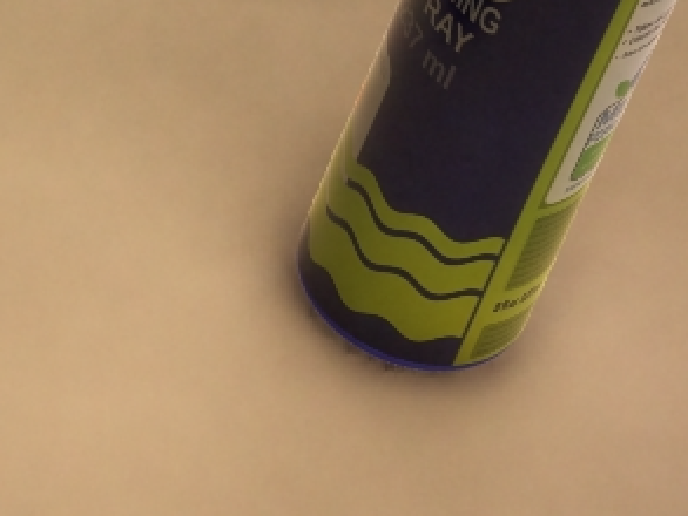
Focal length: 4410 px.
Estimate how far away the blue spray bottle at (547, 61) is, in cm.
86.8
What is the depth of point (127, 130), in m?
0.955
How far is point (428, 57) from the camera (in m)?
0.874
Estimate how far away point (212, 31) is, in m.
0.984
